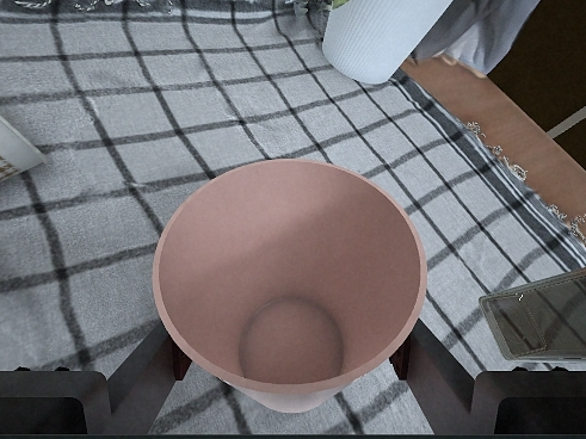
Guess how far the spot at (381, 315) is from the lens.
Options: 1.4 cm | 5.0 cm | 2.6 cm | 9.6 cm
9.6 cm
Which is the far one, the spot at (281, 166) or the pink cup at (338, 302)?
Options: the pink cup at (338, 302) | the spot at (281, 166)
the pink cup at (338, 302)
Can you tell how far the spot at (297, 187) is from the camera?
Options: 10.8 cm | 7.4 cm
10.8 cm
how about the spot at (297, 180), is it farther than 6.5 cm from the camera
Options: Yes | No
Yes
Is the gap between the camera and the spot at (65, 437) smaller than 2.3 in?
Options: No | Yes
Yes
